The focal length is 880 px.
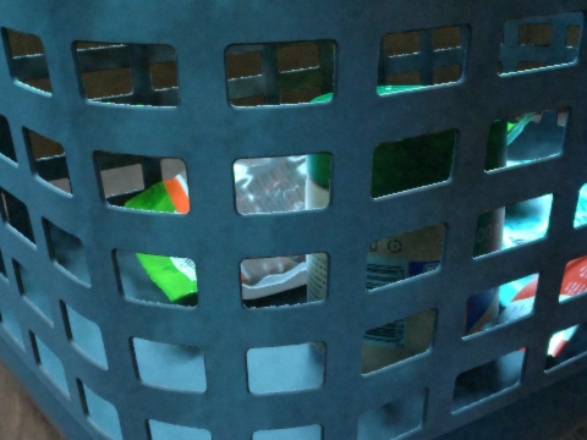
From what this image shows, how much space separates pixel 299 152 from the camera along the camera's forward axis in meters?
0.175

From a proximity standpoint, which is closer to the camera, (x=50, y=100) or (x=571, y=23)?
(x=50, y=100)

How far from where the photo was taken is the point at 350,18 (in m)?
0.166

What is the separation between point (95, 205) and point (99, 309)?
2.8 cm

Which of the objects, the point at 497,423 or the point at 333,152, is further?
the point at 497,423

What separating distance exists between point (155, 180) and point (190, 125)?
0.258 meters

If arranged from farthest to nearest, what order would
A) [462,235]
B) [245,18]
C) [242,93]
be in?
[242,93] > [462,235] > [245,18]

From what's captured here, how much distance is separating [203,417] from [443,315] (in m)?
0.062

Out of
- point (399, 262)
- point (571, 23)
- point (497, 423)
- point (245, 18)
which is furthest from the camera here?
point (571, 23)

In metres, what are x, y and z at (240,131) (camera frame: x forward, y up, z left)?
(0.171, 0.017, 0.010)

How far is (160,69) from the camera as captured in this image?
65.6 cm

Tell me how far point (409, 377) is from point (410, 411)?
2.47 inches

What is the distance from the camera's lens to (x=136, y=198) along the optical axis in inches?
15.66

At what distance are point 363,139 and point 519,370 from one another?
14.7 centimetres

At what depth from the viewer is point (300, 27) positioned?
0.164 metres

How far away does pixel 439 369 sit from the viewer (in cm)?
22.1

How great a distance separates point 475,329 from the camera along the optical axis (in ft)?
0.935

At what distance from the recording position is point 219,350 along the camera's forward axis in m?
0.194

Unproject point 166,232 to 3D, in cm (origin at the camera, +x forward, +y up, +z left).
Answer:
(18.3, -0.3, 2.6)

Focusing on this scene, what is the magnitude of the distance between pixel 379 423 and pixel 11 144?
0.681 feet

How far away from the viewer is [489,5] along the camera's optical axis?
0.604 ft

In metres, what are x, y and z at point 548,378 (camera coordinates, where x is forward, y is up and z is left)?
(0.252, -0.045, -0.073)

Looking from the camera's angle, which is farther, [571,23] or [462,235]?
[571,23]
